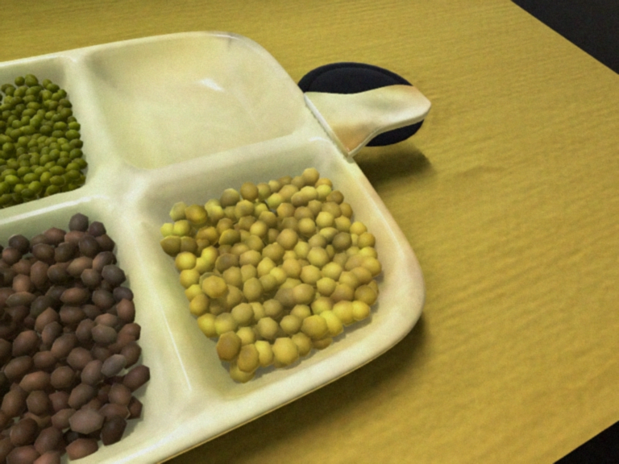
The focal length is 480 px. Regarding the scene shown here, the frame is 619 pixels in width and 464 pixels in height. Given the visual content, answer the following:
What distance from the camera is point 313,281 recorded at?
5.34 inches

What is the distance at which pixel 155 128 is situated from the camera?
188 millimetres

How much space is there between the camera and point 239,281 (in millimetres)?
134

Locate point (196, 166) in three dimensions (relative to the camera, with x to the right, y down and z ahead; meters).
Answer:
(-0.036, -0.021, 0.153)

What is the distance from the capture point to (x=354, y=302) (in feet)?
0.429

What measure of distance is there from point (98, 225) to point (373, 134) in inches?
3.63

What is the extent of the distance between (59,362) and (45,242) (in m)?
0.036

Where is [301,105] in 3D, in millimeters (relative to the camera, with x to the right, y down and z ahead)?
(-3, -47, 178)

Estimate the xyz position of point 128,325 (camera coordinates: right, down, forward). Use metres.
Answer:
(-0.047, 0.024, 0.125)

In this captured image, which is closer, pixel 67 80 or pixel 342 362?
pixel 342 362

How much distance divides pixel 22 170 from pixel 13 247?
1.39 inches

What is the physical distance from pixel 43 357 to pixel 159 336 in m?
0.029

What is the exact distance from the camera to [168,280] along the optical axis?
129 mm

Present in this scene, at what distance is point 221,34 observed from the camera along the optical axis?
203mm

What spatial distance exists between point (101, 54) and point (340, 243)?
12.8cm

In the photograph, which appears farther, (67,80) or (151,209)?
(67,80)

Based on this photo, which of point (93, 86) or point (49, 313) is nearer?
point (49, 313)

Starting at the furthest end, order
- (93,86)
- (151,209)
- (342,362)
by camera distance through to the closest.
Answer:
(93,86) → (151,209) → (342,362)

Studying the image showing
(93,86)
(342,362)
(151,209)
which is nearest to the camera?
(342,362)

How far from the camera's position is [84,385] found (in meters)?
0.114

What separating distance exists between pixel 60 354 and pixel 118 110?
0.341 ft

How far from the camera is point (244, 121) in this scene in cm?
19.5

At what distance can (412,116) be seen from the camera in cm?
17.0
